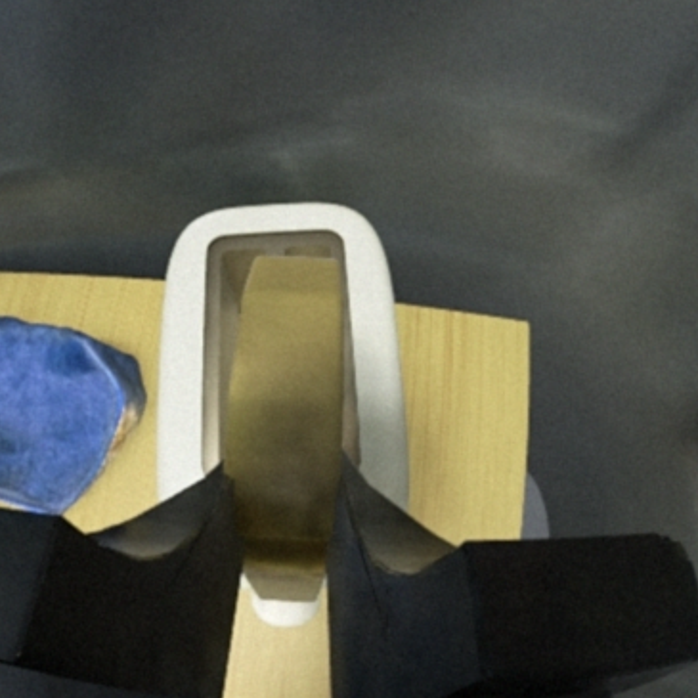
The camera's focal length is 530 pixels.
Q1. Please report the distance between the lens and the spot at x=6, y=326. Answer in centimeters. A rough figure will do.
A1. 42 cm.

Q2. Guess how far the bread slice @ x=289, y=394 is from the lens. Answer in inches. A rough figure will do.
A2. Close to 4 in.

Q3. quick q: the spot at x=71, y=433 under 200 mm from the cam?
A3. no

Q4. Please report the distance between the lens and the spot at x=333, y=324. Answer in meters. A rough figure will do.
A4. It's about 0.12 m away.

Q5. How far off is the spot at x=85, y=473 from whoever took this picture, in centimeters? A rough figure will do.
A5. Estimated at 41 cm.

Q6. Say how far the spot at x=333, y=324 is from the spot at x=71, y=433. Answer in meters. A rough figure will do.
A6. Roughly 0.38 m.

